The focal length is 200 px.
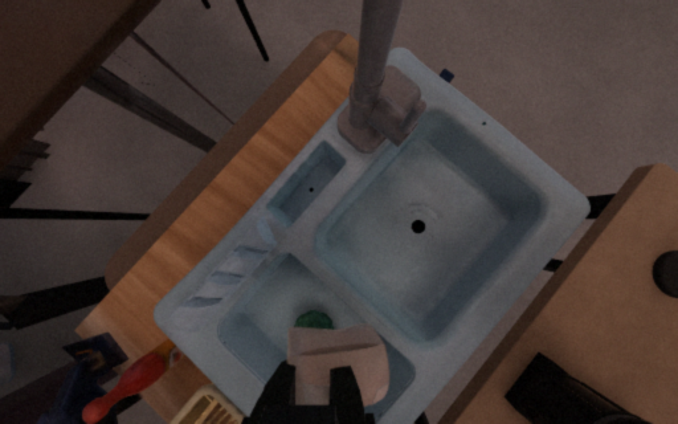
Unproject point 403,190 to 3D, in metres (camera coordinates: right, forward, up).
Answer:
(0.084, 0.266, 0.029)

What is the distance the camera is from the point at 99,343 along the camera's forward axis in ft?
0.92

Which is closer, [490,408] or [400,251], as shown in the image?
[400,251]

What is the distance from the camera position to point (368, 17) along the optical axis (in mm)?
98

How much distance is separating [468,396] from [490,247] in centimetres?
25.1

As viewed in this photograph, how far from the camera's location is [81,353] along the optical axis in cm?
27.3

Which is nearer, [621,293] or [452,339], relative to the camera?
[452,339]

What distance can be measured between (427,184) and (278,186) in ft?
0.61

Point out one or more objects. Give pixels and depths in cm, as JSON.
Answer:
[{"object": "grey toy faucet", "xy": [396, 126], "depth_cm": 16.3}, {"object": "red ketchup bottle", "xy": [141, 375], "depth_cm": 21.7}]

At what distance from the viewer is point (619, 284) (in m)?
0.31

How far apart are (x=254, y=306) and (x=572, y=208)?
0.37 m

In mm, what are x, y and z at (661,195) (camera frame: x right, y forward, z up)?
(502, 317, 26)

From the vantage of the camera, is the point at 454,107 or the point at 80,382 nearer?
the point at 454,107

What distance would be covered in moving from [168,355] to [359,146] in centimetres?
33.4

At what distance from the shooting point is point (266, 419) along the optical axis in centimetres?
7.2

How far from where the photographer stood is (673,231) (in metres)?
0.31

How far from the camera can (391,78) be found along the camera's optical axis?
0.21 m

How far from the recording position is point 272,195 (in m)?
0.21
